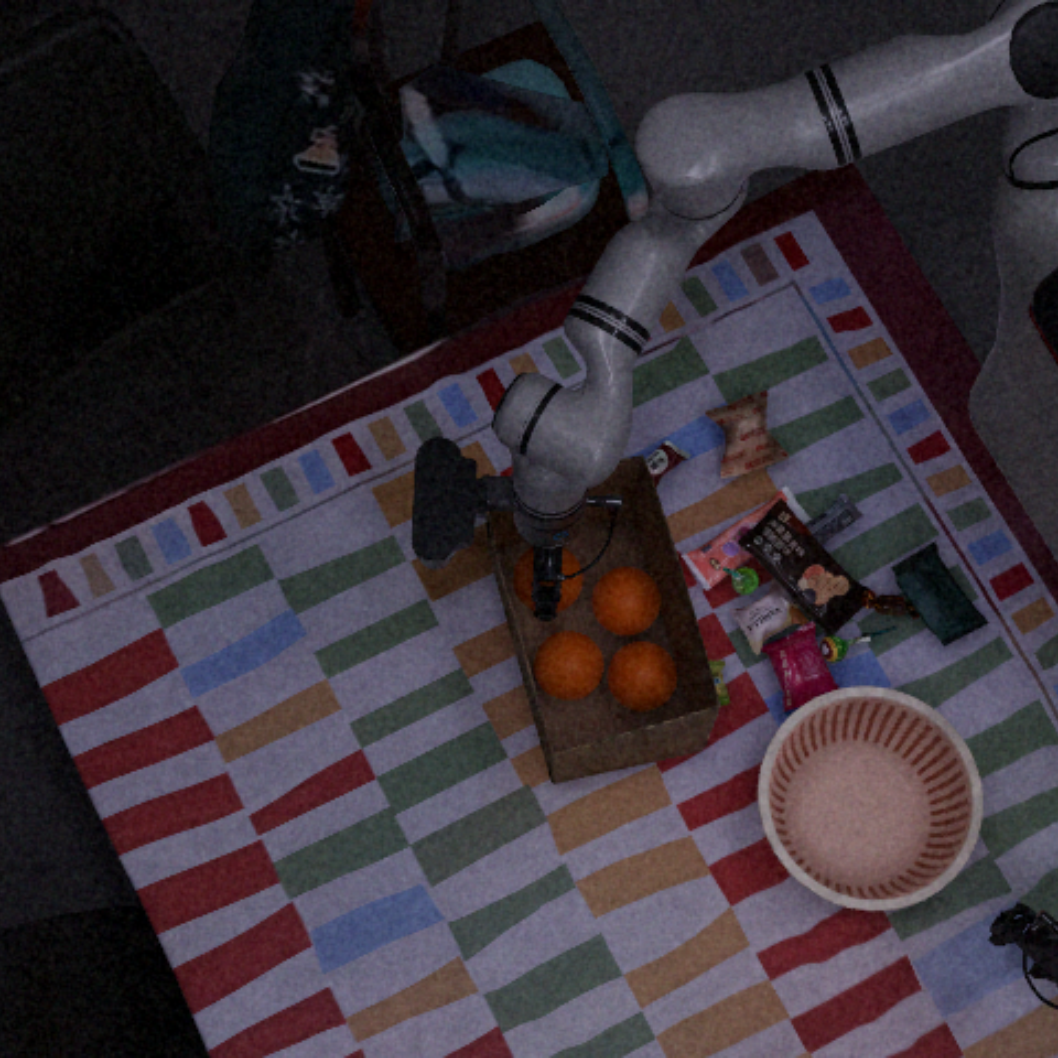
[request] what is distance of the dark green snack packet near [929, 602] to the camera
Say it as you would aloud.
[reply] One hundred seventy-six centimetres.
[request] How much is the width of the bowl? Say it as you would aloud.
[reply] Nineteen centimetres.
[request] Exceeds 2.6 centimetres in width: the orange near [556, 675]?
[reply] Yes.
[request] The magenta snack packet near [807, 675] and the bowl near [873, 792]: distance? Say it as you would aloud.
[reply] Twelve centimetres.
